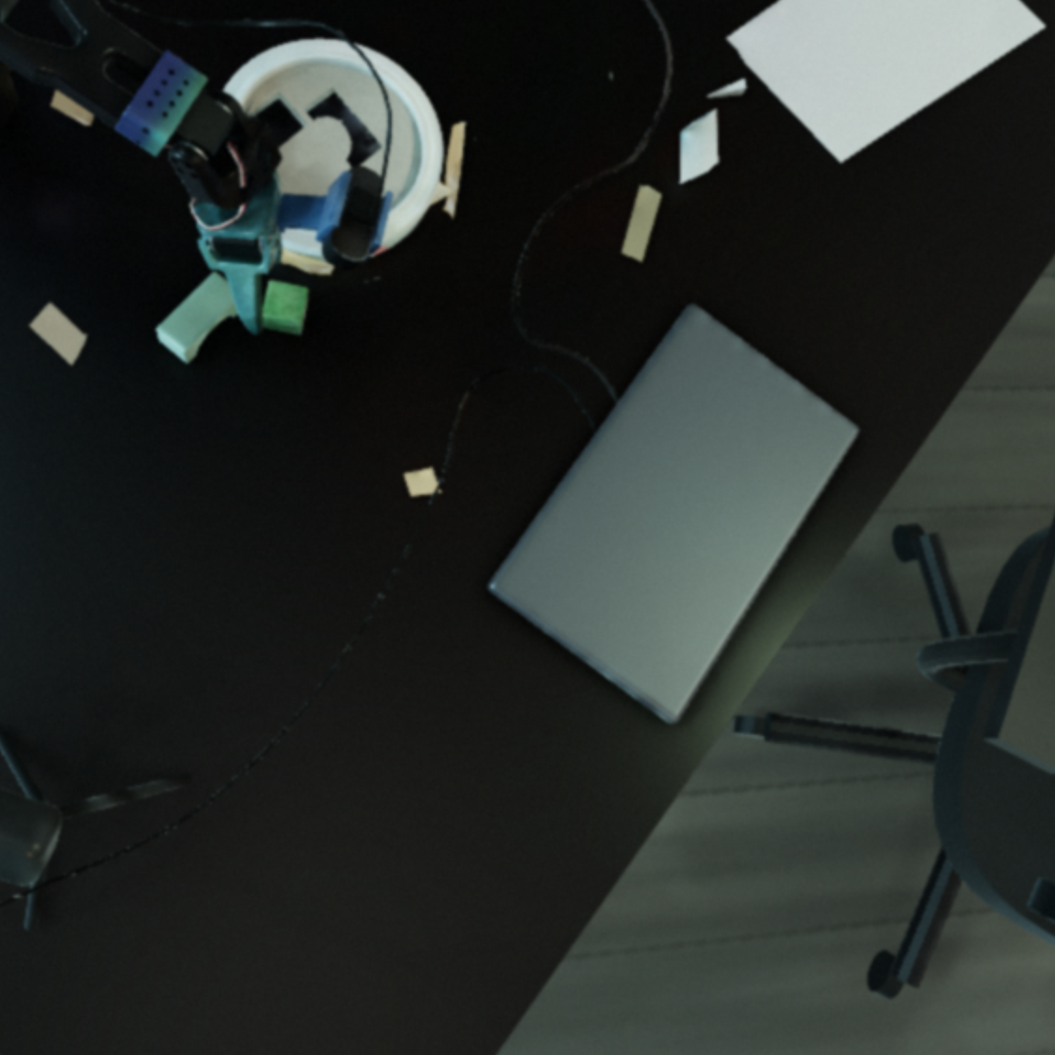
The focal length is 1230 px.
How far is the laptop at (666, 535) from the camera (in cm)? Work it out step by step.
True size: about 28.9 cm
Edge pixels: (579, 657), (784, 371)
Apparent size = sqrt((784 - 579)^2 + (657 - 371)^2) = 352 px
Depth = focal length * true size / apparent size = 1230 * 28.9 / 352 = 101.0 cm
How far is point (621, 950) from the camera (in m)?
1.599
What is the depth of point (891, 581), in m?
1.807
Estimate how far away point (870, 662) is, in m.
1.770
